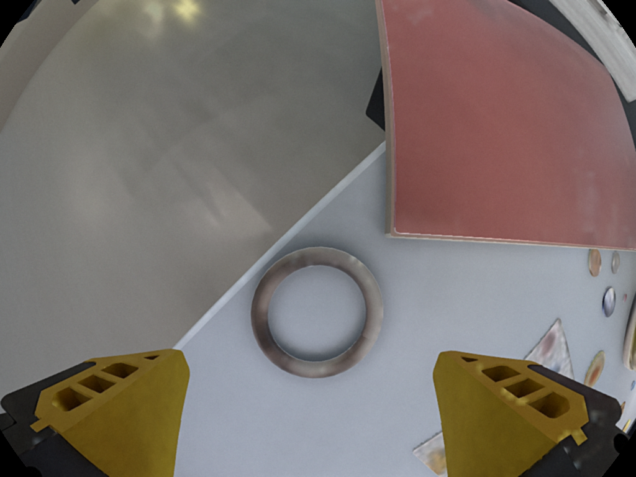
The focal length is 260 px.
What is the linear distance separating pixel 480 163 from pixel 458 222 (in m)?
0.041

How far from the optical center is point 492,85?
126 mm

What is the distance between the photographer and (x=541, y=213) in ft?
0.405

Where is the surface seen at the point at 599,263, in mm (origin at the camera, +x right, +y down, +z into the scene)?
(261, 23, 132)

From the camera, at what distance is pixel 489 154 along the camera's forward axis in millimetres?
125

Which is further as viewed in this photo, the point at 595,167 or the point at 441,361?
the point at 595,167

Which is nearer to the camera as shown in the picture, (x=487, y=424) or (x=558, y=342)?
(x=487, y=424)

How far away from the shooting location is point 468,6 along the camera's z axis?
0.421 feet

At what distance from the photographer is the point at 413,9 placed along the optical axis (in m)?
0.128

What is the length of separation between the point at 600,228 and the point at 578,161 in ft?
0.203

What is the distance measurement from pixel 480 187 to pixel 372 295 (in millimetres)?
87

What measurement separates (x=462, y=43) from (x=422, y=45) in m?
0.038

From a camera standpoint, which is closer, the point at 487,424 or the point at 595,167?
the point at 487,424

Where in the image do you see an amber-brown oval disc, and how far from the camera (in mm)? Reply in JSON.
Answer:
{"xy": [593, 258], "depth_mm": 132}

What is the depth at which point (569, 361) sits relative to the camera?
13.1 cm

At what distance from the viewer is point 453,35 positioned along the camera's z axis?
12.7 cm

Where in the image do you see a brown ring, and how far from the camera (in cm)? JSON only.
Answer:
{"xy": [271, 350], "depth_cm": 12.6}

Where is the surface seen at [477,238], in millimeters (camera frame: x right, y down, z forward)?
(89, 0, 124)

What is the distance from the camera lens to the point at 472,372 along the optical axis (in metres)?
0.059
